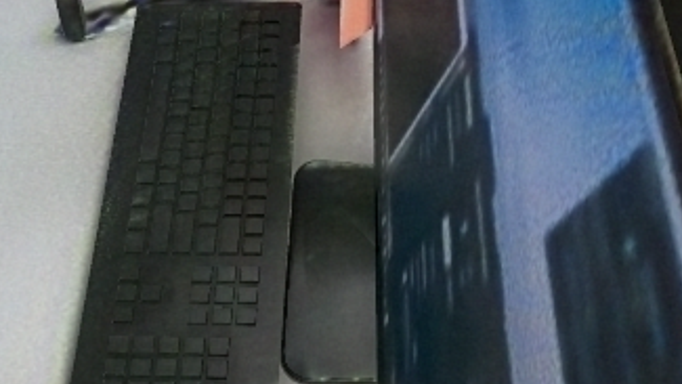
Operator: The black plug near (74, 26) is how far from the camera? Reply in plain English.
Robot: 0.744 m or so.
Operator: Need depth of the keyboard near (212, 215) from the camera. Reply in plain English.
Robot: I'd estimate 0.659 m.
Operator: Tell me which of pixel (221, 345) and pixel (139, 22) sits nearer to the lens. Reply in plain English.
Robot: It looks like pixel (221, 345) is nearer.
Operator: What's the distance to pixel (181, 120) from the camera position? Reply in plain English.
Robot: 0.708 m, roughly.
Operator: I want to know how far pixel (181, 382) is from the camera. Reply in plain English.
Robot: I'd say 0.582 m.
